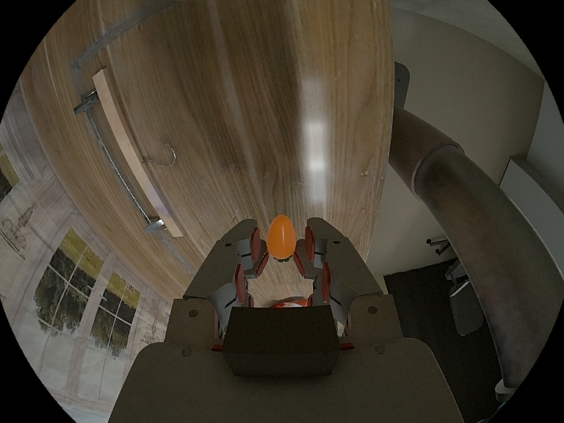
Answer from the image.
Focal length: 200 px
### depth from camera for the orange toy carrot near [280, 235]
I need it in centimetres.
The depth is 21 cm.

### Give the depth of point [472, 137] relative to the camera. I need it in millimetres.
That's 1023 mm.

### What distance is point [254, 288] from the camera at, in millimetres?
Close to 564 mm.

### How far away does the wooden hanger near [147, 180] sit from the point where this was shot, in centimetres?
Maybe 30 cm.

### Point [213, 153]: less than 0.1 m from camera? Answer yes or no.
no

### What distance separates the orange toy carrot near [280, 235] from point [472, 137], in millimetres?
It's about 1812 mm.

